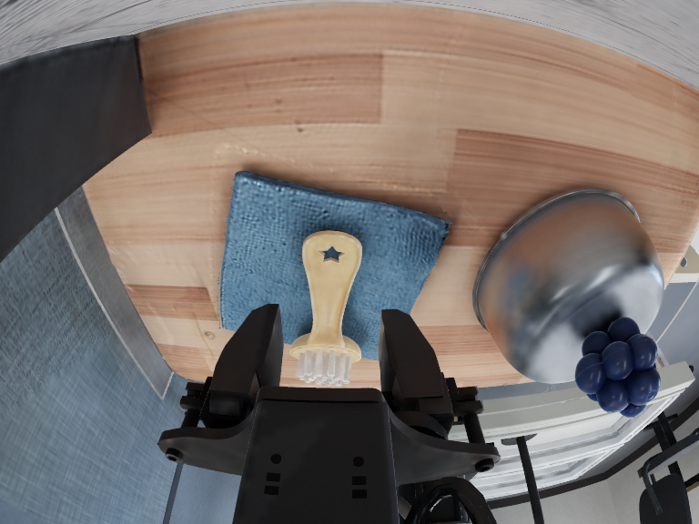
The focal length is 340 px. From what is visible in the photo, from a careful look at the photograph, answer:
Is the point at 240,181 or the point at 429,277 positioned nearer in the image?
the point at 240,181

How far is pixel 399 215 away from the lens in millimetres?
148

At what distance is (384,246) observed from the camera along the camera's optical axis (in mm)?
158

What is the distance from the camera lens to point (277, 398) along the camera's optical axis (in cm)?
6.6

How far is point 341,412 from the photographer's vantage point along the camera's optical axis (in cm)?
6.4

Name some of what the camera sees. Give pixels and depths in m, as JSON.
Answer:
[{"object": "yellow brush", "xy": [317, 347], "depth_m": 0.173}, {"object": "silver bowl", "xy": [558, 241], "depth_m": 0.131}, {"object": "blue grapes", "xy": [633, 380], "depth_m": 0.102}]

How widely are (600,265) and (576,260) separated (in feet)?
0.036

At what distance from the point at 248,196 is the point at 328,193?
3.4cm

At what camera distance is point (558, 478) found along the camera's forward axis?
55.7 cm

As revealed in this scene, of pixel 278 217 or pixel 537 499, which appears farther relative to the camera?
pixel 537 499

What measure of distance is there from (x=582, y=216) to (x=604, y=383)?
0.076 m

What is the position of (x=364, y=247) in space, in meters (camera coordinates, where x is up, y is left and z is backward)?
(0.007, -0.007, -0.159)

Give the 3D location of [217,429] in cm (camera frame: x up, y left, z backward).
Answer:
(-4.5, 3.5, -7.9)

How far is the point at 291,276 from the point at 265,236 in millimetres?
27

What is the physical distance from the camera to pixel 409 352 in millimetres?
108

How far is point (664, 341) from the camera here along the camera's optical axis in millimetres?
1085

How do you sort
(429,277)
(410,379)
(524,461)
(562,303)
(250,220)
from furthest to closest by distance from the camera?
(524,461), (429,277), (250,220), (562,303), (410,379)

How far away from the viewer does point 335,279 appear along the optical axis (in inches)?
6.63
